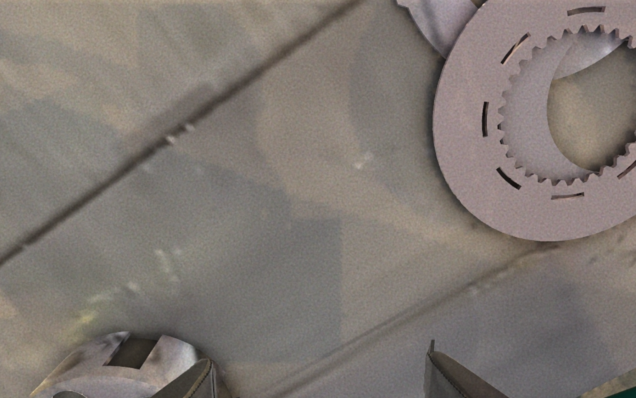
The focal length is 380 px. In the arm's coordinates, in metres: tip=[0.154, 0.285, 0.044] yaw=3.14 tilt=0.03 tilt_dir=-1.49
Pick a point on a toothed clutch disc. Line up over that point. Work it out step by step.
Toothed clutch disc: pixel (462, 97)
Where the gripper would land: (320, 249)
Gap right in the image ≈ 0.054 m
Gap up in the image ≈ 0.065 m
Image right, in the arm's axes = (cos(yaw), sin(yaw)) = (cos(3.14), sin(3.14)) = (-1.000, 0.002)
Image up, in the arm's axes = (-sin(yaw), cos(yaw)) = (-0.002, -1.000)
Move = gap right × image right + gap up × image up = 0.054 × (-1.000, 0.002) + 0.065 × (-0.002, -1.000) = (-0.054, -0.065) m
Goal = tip + move = (0.154, 0.285) + (-0.054, -0.065) = (0.100, 0.220) m
Distance to move = √((-0.054)² + (-0.065)²) = 0.085 m
Lined up before moving (within 0.02 m)? 0.085 ≥ 0.02, so no
